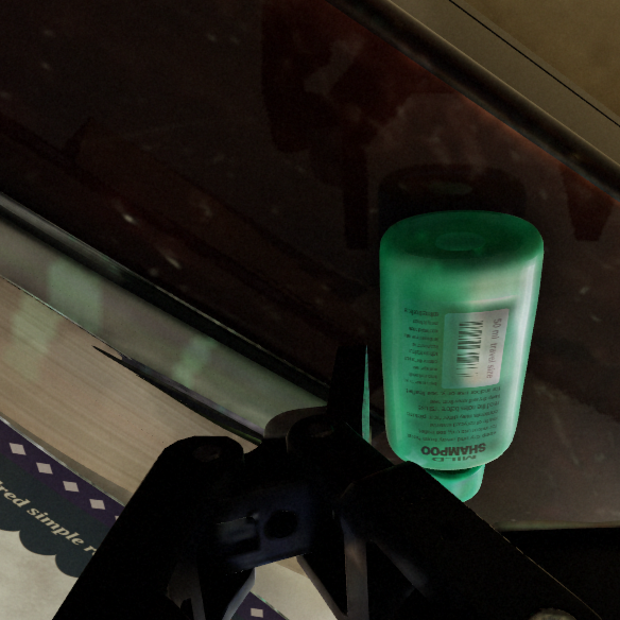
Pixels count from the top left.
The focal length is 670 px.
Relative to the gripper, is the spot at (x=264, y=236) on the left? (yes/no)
yes
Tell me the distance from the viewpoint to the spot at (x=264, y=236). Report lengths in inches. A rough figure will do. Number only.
7
